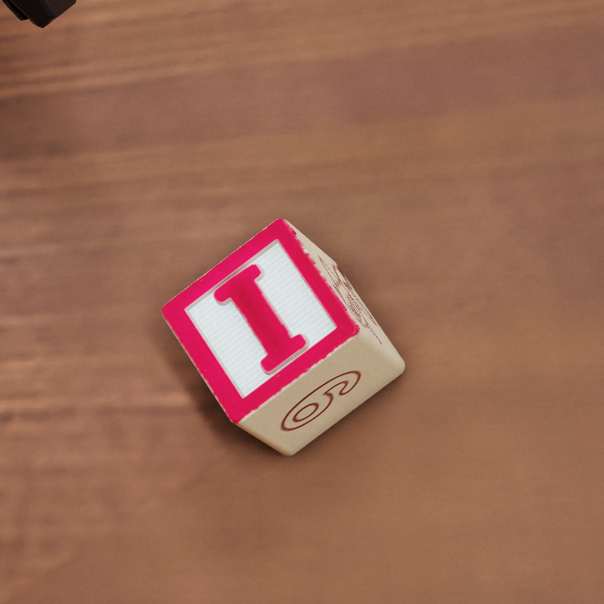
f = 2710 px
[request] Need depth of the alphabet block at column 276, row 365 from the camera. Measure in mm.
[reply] Roughly 499 millimetres
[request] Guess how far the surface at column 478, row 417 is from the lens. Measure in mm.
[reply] Roughly 515 millimetres
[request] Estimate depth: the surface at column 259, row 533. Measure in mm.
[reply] Roughly 524 millimetres
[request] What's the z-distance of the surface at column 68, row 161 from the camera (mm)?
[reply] Roughly 560 millimetres
